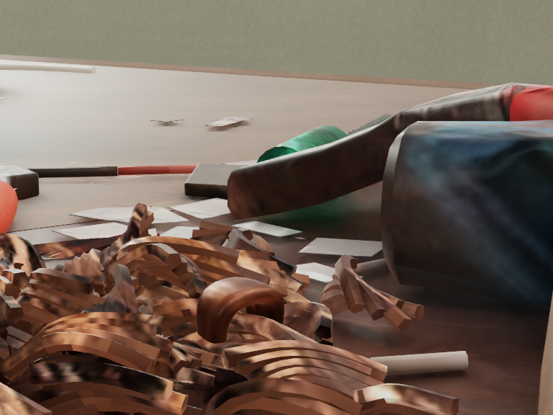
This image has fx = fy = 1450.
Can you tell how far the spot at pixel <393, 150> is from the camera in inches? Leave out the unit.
12.2

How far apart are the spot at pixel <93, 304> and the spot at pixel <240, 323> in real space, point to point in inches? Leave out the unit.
1.3

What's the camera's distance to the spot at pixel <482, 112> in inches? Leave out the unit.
13.5

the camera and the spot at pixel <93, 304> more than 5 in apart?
yes

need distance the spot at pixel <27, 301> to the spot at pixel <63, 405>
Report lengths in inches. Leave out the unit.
2.2

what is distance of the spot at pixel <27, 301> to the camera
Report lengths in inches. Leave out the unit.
10.9

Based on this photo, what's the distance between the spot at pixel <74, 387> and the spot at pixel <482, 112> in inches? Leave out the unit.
6.0

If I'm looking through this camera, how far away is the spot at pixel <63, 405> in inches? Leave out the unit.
8.8

